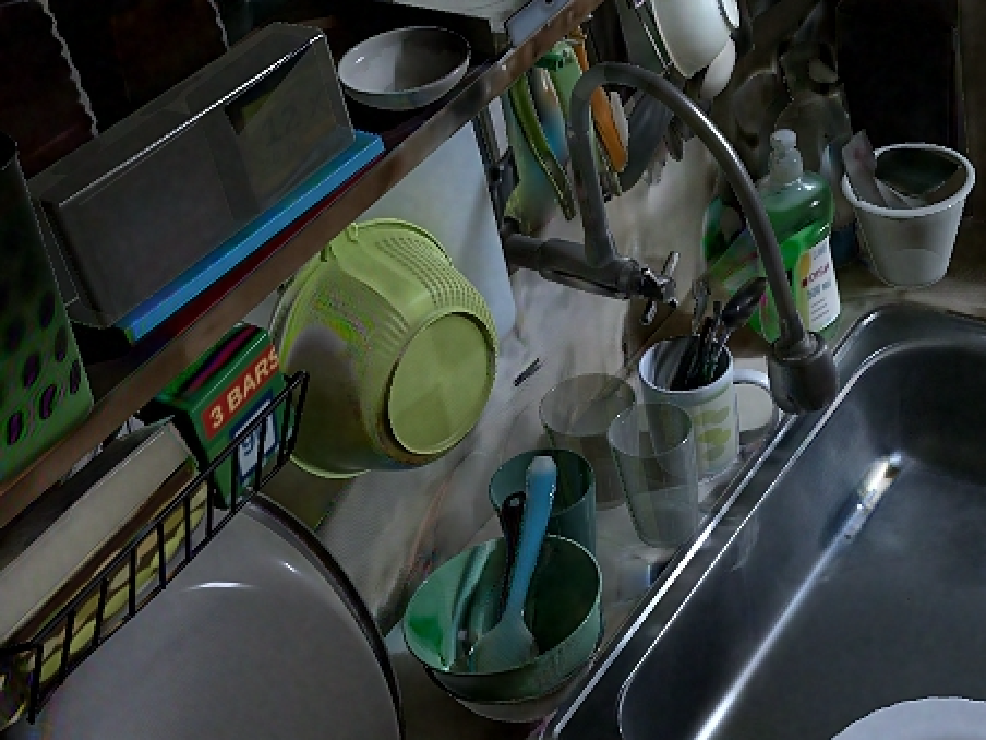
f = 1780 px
The estimated depth of the translucent box from the camera is three feet.
Measured from the camera, the closer of the white bowl at pixel x=374, y=81 and the blue-green spatula is the white bowl.
The distance from the camera to the clear drinking glass at pixel x=633, y=437 comes out to five feet.
